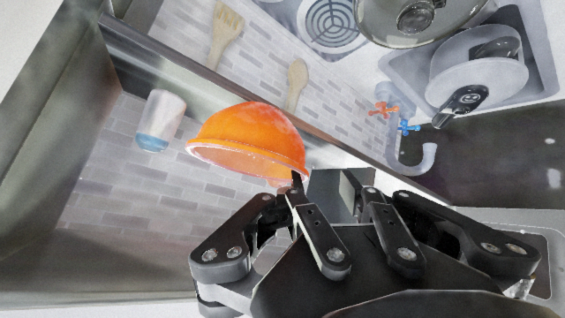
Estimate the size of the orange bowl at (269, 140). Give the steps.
Real span ~ 8.3 cm
Edge pixels: (202, 125), (305, 151)
Span in the image = sqrt((305 - 202)**2 + (151 - 125)**2) = 106 px
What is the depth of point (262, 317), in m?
0.06
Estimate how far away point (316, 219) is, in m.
0.09
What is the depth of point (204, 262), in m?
0.07
